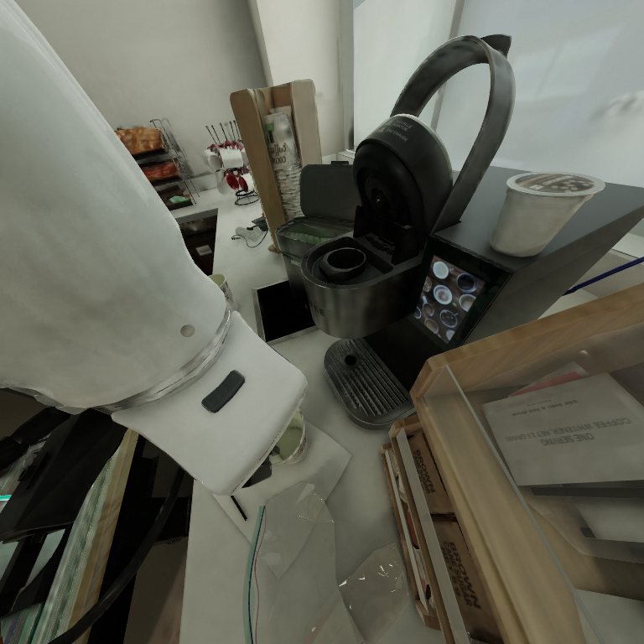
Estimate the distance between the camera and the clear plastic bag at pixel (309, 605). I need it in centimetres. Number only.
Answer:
23.7
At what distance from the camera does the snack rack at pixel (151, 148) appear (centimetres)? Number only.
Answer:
129.7
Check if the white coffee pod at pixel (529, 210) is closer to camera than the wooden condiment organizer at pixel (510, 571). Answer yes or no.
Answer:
No
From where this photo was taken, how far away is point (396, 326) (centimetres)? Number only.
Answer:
32.2
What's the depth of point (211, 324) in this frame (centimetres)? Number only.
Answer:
10.1
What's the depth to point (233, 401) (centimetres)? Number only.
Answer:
9.7
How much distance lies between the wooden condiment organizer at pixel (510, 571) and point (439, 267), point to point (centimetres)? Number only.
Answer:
20.3
